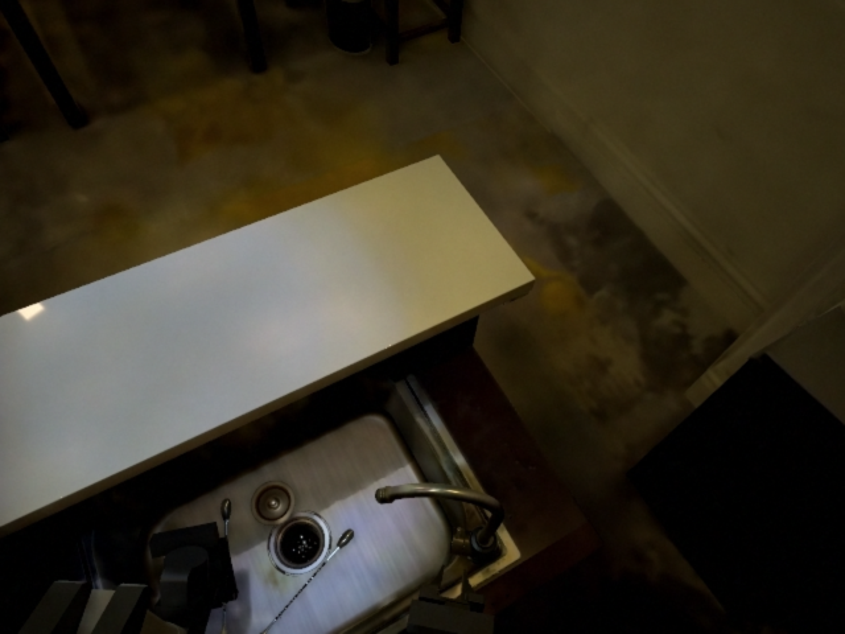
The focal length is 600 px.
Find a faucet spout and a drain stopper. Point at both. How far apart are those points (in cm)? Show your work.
Faucet spout: pixel (491, 528), depth ≈ 77.1 cm
Drain stopper: pixel (268, 498), depth ≈ 110.7 cm
Difference across the image ≈ 38.1 cm
Depth difference = 110.7 - 77.1 = 33.6 cm
Distance = √(difference across the image² + depth difference²) = √(38.1² + 33.6²) = 50.8 cm
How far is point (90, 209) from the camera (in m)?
2.234
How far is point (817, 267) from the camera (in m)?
1.309
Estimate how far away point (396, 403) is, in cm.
109.9
